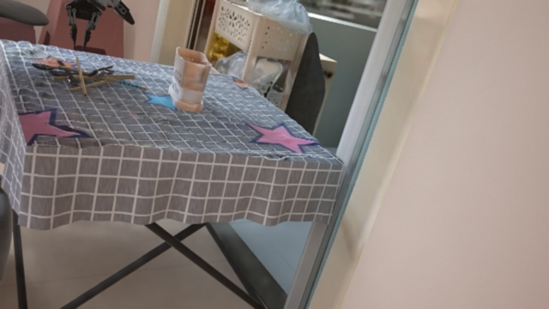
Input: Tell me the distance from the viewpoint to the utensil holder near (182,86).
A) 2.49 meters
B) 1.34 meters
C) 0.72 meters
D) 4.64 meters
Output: B
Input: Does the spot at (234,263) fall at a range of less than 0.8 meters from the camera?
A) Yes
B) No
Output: B
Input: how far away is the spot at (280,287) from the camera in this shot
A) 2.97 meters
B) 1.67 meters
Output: B
